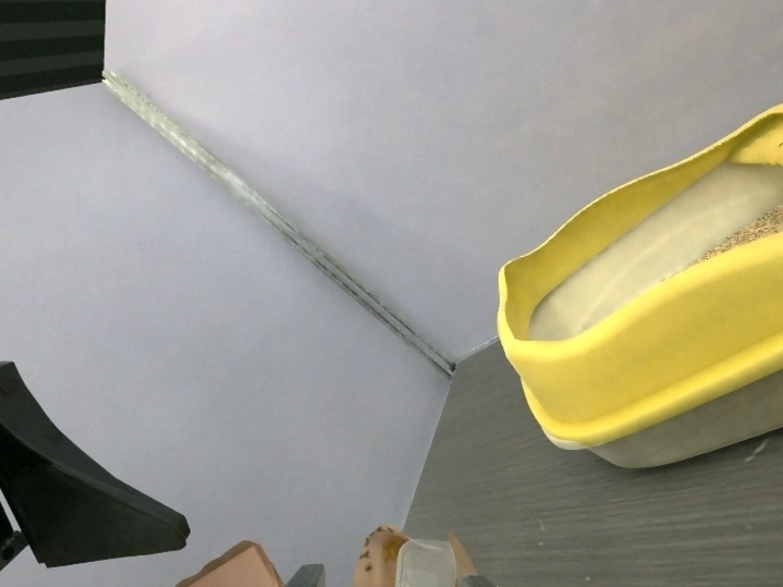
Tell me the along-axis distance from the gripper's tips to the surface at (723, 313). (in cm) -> 14.1 centimetres more.
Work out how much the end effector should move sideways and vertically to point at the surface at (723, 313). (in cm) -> Roughly 21.4 centimetres right and 2.1 centimetres up.
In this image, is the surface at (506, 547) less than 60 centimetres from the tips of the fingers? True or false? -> true
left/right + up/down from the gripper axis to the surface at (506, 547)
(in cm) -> Move the gripper 13.6 centimetres right and 26.4 centimetres down.
